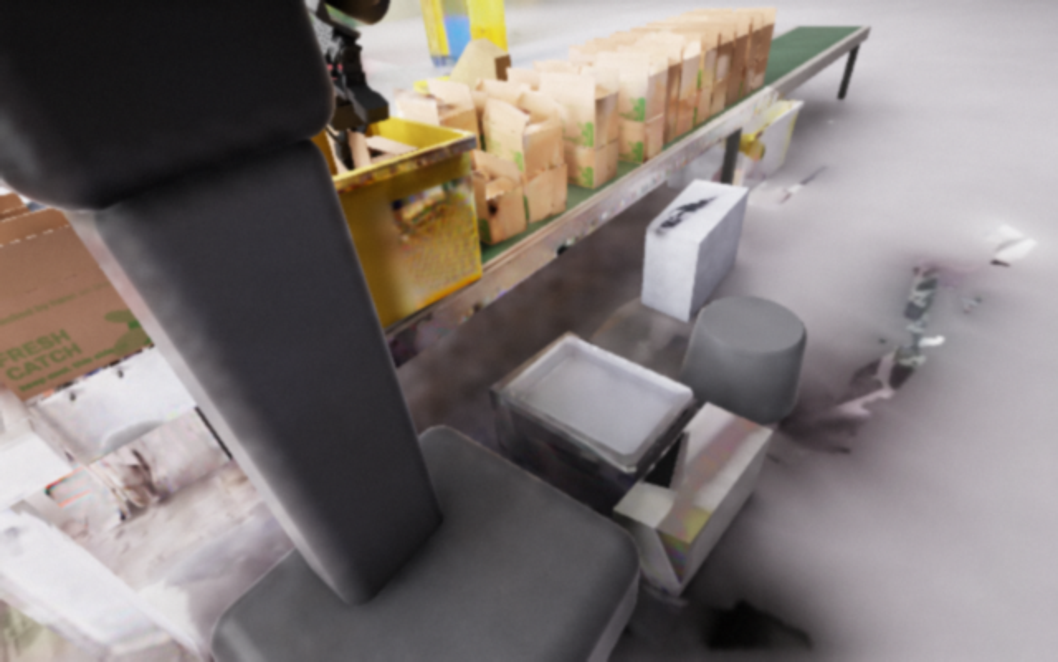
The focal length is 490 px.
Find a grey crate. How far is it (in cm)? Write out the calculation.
Pixel: (633, 412)
Edge pixels: (534, 362), (666, 435)
Apparent span = √((666 - 534)² + (435 - 362)²) = 151 px
Actual span ≈ 32.0 cm
Depth = focal length · actual span / apparent span = 490 · 32.0 / 151 = 103.8 cm
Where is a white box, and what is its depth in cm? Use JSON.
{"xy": [685, 242], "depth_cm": 138.5}
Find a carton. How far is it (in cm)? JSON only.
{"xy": [523, 138], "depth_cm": 113.4}
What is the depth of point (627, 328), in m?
1.52
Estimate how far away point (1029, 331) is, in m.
1.36
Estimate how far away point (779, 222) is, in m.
2.00
